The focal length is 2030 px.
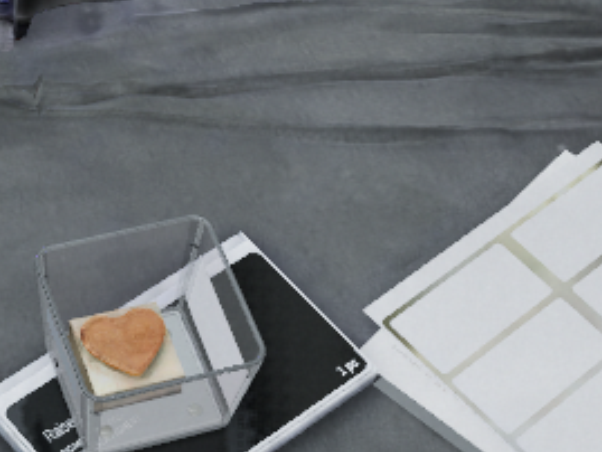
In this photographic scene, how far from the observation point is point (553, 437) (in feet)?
3.825

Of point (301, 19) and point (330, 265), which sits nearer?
point (330, 265)

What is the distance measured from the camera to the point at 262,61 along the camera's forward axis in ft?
4.225

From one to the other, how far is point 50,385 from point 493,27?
40.9 cm

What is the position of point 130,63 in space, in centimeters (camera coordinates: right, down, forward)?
(-10.7, -10.2, 127.2)

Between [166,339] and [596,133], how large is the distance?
1.137 feet

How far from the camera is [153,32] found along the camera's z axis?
4.230ft

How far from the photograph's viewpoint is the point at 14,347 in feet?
3.758

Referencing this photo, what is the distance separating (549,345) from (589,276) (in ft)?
0.199

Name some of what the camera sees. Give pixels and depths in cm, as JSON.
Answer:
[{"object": "clear container", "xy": [121, 265], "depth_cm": 110.7}, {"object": "white label sheets", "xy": [582, 327], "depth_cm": 121.5}]

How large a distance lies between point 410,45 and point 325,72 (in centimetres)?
6.5

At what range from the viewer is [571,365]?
1.197 meters

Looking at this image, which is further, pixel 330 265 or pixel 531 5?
pixel 531 5

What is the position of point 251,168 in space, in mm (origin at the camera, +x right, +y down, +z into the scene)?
(-30, -35, 1251)

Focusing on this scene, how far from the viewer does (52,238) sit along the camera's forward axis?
119.7cm

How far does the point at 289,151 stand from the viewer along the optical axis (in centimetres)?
126.4

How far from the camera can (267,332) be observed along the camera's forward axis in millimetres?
1159
